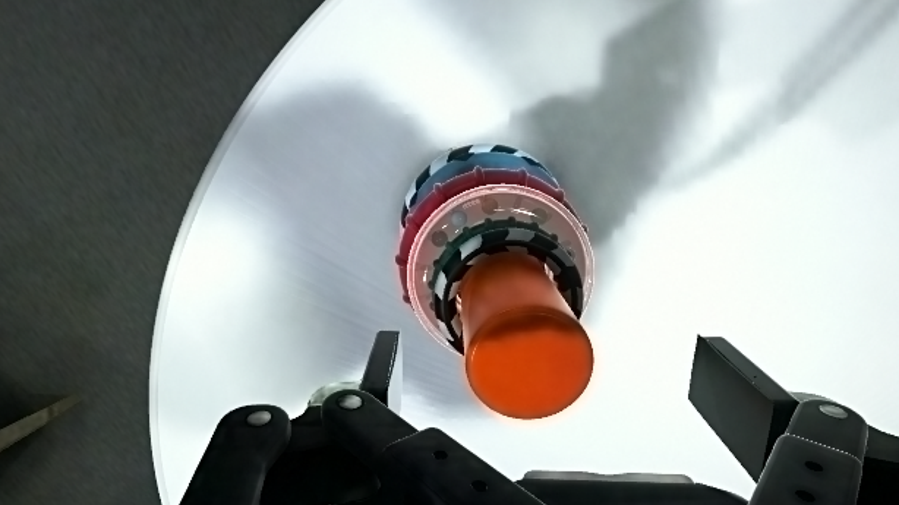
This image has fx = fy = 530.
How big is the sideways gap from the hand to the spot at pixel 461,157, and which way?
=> 0.7 in left
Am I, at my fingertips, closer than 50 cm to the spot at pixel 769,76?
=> Yep
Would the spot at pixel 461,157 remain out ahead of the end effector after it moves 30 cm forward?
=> Nope
